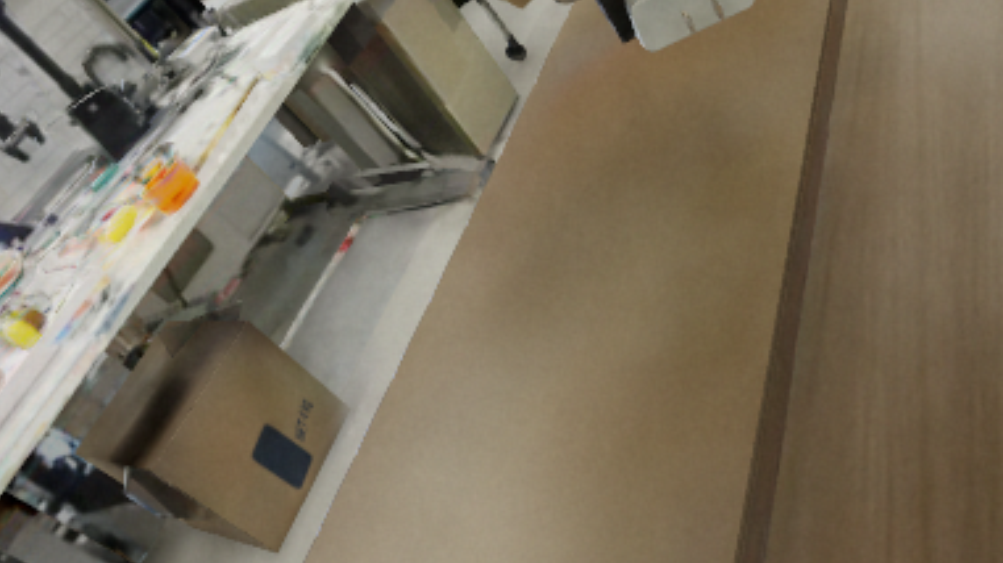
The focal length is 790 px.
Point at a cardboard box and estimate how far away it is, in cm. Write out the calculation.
Location: (256, 409)
Opposite edges: (137, 365), (310, 487)
Size in the image = √((310 - 137)² + (487 - 365)²) = 212 px
True size ≈ 42.8 cm
Depth = focal length × true size / size in the image = 790 × 42.8 / 212 = 159.5 cm
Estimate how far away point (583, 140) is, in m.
0.348
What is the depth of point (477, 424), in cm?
26.6
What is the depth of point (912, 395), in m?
0.321
